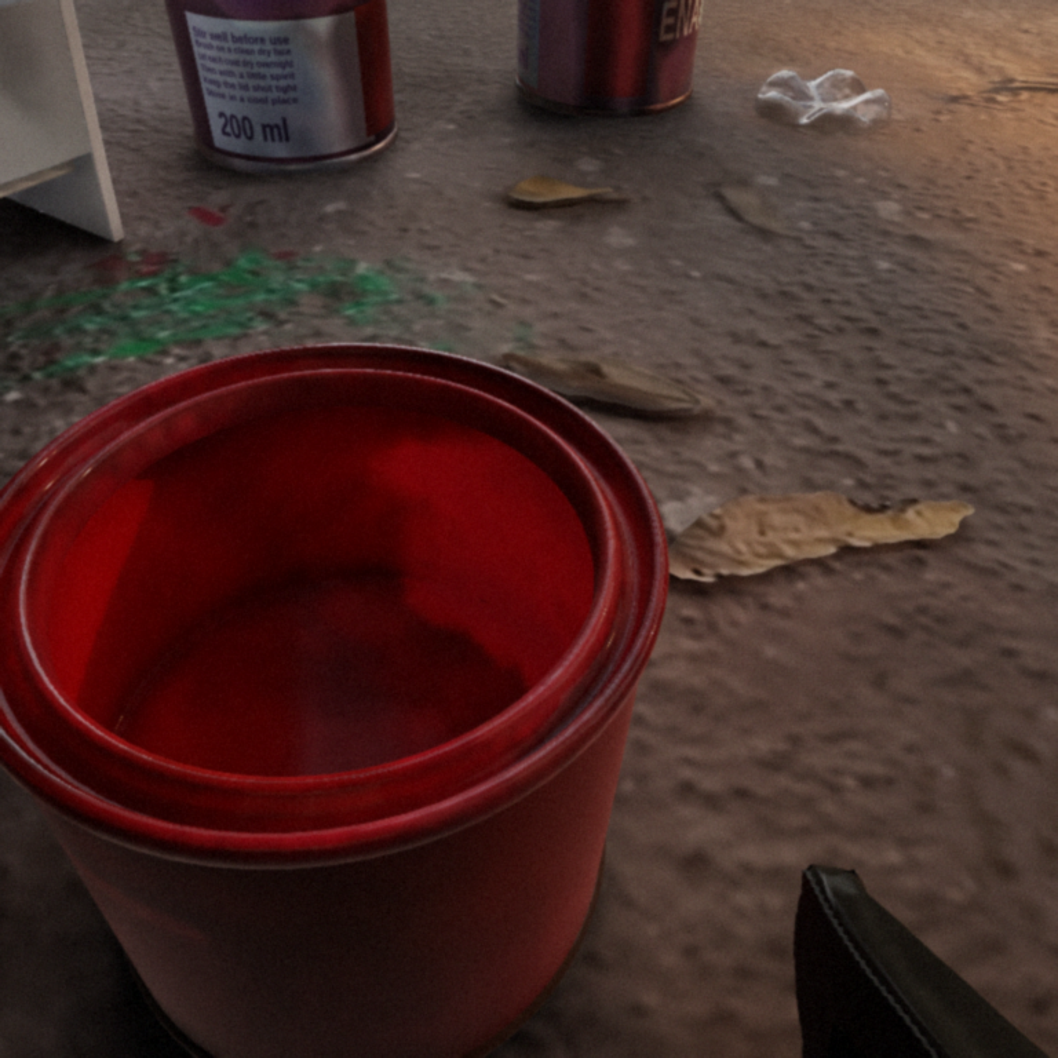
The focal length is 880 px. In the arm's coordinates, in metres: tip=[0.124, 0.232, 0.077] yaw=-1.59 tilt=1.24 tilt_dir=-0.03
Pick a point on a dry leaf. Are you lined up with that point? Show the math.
Dry leaf: at (831, 525)
Going straight down, the gripper lands at: (386, 991)
Offset right in the image ≈ 0.088 m
Offset up in the image ≈ 0.107 m
Image right, in the arm's axes = (cos(yaw), sin(yaw)) = (cos(-1.59), sin(-1.59)) = (-0.019, -1.000)
Image up, in the arm's axes = (-sin(yaw), cos(yaw)) = (1.000, -0.019)
Move = offset right · image right + offset up · image up = 0.088 · (-0.019, -1.000) + 0.107 · (1.000, -0.019) = (0.105, -0.090) m
Goal = tip + move = (0.124, 0.232) + (0.105, -0.090) = (0.229, 0.142) m
Length of the move = √(0.105² + (-0.090)²) = 0.138 m
Lined up (within 0.02 m)? 0.138 ≥ 0.02, so no
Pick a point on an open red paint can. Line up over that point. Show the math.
Open red paint can: at (222, 613)
Going straight down, the gripper lands at: (386, 991)
Offset right in the image ≈ -0.035 m
Offset up in the image ≈ 0.060 m
Image right, in the arm's axes = (cos(yaw), sin(yaw)) = (cos(-1.59), sin(-1.59)) = (-0.019, -1.000)
Image up, in the arm's axes = (-sin(yaw), cos(yaw)) = (1.000, -0.019)
Move = offset right · image right + offset up · image up = -0.035 · (-0.019, -1.000) + 0.060 · (1.000, -0.019) = (0.061, 0.034) m
Goal = tip + move = (0.124, 0.232) + (0.061, 0.034) = (0.185, 0.266) m
Length of the move = √(0.061² + 0.034²) = 0.070 m
Lined up already (within 0.02 m)? 0.070 ≥ 0.02, so no
